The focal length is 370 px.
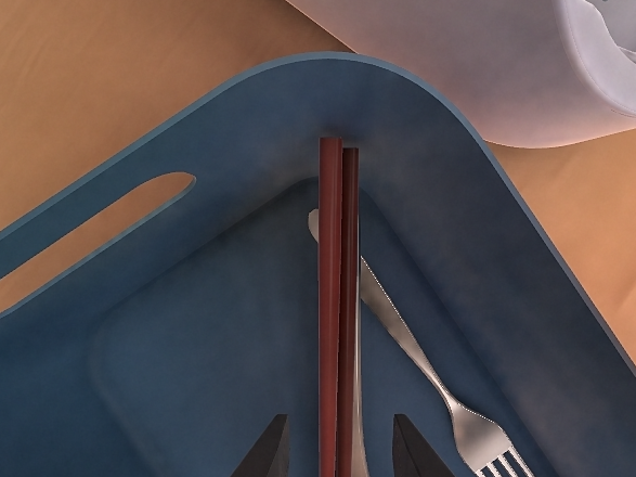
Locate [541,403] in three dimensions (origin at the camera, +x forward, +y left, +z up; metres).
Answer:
(0.128, -0.078, -0.057)

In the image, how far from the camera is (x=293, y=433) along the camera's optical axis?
0.17 meters

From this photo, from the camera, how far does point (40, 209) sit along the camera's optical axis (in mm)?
67

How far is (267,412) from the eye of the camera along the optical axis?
6.85 inches

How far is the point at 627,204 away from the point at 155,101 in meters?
0.22

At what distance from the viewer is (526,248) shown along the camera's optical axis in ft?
0.25

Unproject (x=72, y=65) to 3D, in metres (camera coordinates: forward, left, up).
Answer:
(0.169, 0.112, 0.080)

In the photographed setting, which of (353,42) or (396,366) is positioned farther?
(396,366)

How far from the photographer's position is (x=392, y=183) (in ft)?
0.41

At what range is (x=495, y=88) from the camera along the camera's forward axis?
95 millimetres

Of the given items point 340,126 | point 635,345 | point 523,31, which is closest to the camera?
point 523,31

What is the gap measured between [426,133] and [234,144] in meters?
0.04

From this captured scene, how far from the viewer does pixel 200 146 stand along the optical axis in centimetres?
7.9

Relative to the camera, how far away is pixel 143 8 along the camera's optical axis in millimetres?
165

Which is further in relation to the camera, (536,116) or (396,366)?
(396,366)

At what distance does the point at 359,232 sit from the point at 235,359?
86mm

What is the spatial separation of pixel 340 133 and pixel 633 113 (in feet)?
0.24

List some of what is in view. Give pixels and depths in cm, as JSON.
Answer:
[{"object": "chopstick", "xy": [333, 268], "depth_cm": 10.9}, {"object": "table fork", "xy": [492, 442], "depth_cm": 16.7}]
